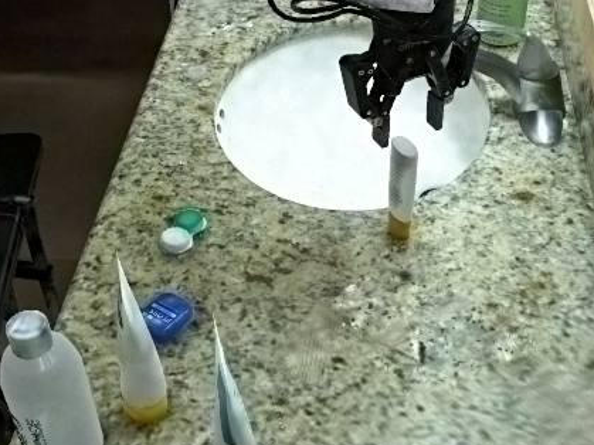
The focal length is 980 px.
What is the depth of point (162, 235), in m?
1.021
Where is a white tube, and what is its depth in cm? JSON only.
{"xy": [406, 165], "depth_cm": 97.6}
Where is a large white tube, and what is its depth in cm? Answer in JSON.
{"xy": [135, 367], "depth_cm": 80.1}
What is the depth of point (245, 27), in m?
1.383
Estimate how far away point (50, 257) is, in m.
2.333
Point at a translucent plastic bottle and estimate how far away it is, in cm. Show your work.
Position in the image: (47, 438)
Endpoints: (12, 419), (91, 393)
Apparent span = √((91 − 12)² + (419 − 393)²) = 83 px
Real span ≈ 6.2 cm
Distance = focal length × real span / apparent span = 980 × 6.2 / 83 = 73.2 cm
